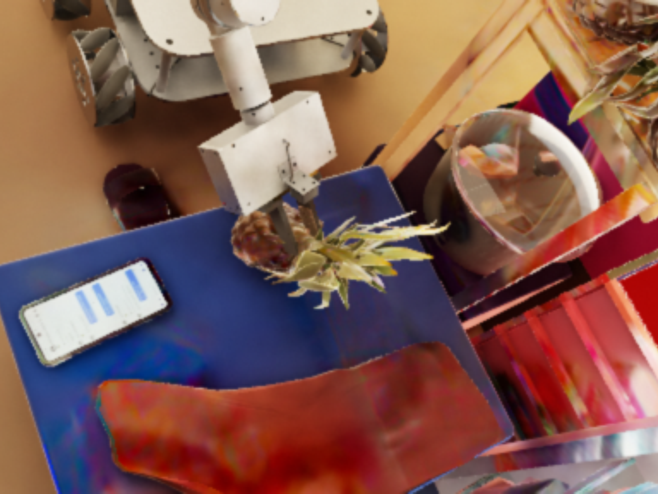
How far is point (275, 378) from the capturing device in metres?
0.850

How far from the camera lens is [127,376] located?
2.583ft

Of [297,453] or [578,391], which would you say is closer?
[297,453]

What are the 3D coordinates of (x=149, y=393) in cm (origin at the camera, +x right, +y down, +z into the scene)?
(-21.5, 17.6, 77.3)

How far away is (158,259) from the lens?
857 mm

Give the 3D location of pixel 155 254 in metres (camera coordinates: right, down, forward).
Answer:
(-0.232, 0.010, 0.859)

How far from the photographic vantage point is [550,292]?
1255mm

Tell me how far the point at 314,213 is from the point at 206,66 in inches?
24.64

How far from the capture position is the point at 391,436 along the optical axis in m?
0.834

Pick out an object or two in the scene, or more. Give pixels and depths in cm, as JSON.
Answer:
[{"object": "pineapple", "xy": [365, 254], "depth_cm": 72.5}, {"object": "smartphone", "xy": [136, 292], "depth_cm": 81.9}, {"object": "red-orange cloth", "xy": [316, 427], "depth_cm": 81.1}]

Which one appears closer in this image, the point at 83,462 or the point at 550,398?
the point at 83,462

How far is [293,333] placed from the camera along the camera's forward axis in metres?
0.883

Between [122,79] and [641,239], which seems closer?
[641,239]

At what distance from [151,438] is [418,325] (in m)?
0.410

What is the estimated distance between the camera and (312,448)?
795 millimetres

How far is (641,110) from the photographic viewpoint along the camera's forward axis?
2.137 ft

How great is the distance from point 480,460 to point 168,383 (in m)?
0.501

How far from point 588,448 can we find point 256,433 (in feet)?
1.333
